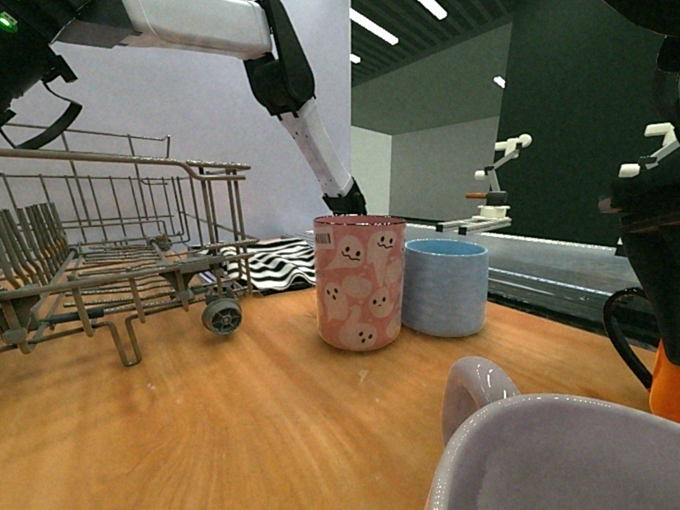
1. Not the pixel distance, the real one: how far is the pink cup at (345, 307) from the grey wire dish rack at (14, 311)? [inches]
The distance from the pink cup at (345, 307) to the grey wire dish rack at (14, 311) is 8.3 inches.
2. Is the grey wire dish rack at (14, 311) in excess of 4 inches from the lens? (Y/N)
Y
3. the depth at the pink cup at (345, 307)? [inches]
Along the camera's viewing axis, the pink cup at (345, 307) is 8.6 inches out.
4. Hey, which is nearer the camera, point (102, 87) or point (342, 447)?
Comparing point (102, 87) with point (342, 447), the nearer to the camera is point (342, 447).
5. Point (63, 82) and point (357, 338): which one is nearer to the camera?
When point (63, 82) and point (357, 338) are compared by distance to the camera, the closer is point (357, 338).
